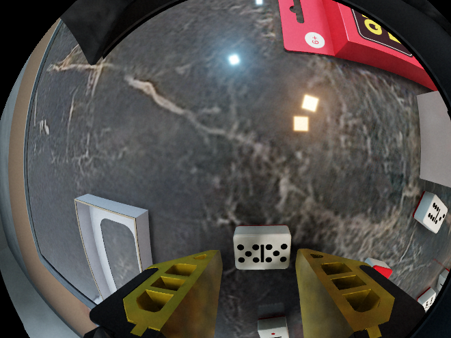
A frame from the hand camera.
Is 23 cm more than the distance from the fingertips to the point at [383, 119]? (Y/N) Y
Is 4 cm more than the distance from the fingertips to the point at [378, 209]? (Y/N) N
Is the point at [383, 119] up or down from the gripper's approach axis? up
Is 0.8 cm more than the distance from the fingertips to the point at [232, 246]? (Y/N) N
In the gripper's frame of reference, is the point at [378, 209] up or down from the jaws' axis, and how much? 2.2 cm up
